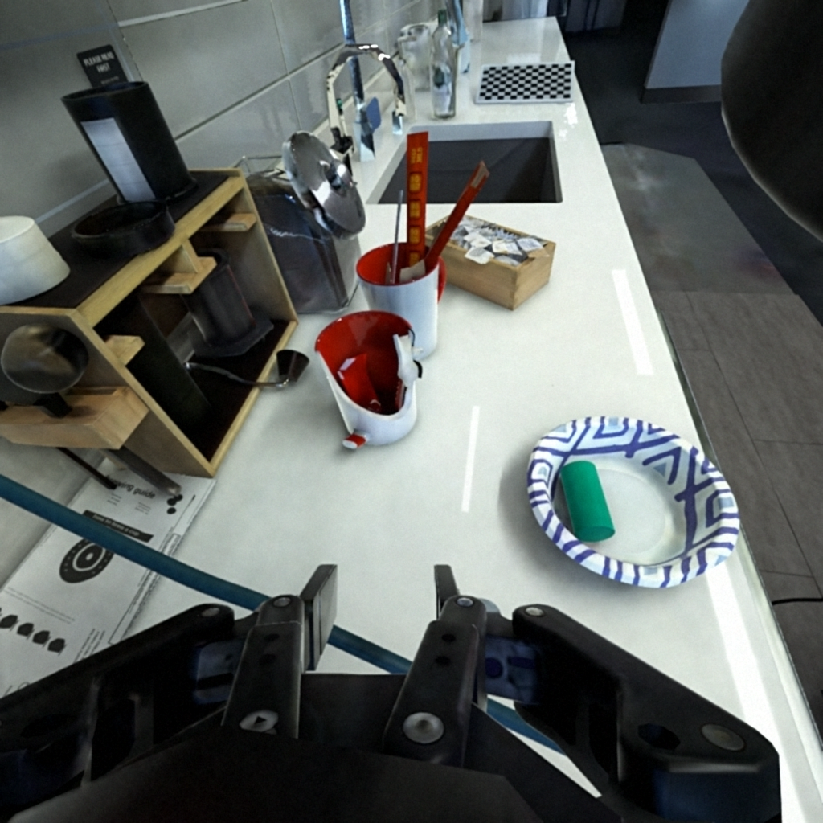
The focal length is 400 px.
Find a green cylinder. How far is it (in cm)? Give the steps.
Position in the image: (581, 485)
Edge pixels: (573, 461), (597, 541)
Apparent size = sqrt((597 - 573)^2 + (541 - 461)^2) = 84 px
Real size: about 6.7 cm
Distance = focal length * real size / apparent size = 400 * 6.7 / 84 = 31.9 cm
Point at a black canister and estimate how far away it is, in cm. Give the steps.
Position in the image: (143, 168)
Edge pixels: (97, 161), (167, 126)
Apparent size = sqrt((167 - 97)^2 + (161 - 126)^2) = 78 px
Real size: about 6.7 cm
Distance = focal length * real size / apparent size = 400 * 6.7 / 78 = 34.4 cm
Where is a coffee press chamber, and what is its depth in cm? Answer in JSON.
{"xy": [227, 338], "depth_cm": 47.9}
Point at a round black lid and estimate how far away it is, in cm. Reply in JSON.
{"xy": [133, 220], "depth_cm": 35.0}
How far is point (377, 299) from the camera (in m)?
0.426
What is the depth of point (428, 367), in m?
0.486
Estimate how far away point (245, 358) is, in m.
0.503
